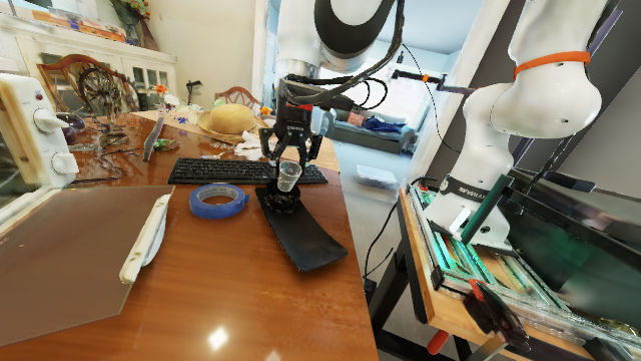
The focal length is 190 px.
Q1. If I'm looking through this camera, how far away is the black rectangular tray located at (303,238) in inches?
A1. 14.8

Q2. Find the real distance, not the image one, between the straw hat located at (239,114) and the dark metallic ornament located at (110,135). Measure in inches.
A2. 15.9

Q3. Quick one: the blue tape roll located at (237,203) nearer the lens than the straw hat located at (239,114)?
A3. Yes.

Q4. If I'm looking through this camera, how far away is the clear cup located at (287,166) in inches?
A4. 17.5

Q5. Of the two, the dark metallic ornament located at (110,135) and the spot at pixel (188,264), which is closest to the camera?
A5. spot at pixel (188,264)

